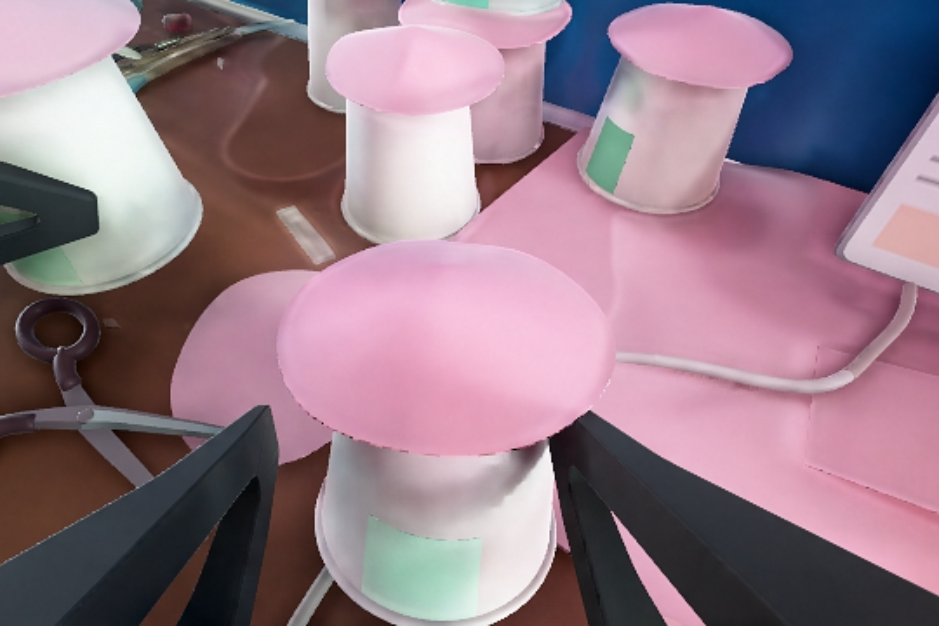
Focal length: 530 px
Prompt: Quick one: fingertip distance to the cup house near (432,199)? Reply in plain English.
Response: roughly 5.6 inches

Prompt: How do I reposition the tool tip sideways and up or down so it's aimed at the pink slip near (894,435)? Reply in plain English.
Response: Jog 6.4 inches to the right and 1.9 inches down.

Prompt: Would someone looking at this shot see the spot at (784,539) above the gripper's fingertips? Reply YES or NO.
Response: NO.

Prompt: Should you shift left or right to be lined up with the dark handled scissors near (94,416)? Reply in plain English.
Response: It's left for the dark handled scissors near (94,416).

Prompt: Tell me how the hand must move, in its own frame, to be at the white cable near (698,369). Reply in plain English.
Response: In the end effector's own frame, reaching the white cable near (698,369) takes a move of 4.2 inches to the right, 1.5 inches down and 2.7 inches forward.

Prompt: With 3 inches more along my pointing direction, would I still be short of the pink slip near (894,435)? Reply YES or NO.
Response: NO

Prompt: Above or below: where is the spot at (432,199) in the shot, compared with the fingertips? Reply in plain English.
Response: In the shot, the spot at (432,199) is above the fingertips.

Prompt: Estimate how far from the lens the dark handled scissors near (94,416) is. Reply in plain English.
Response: 7.5 inches or so.

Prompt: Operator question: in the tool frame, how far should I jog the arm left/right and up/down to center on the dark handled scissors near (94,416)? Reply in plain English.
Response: To center the dark handled scissors near (94,416) on the tool axis, the gripper moves 4.5 inches to the left and 1.9 inches down.

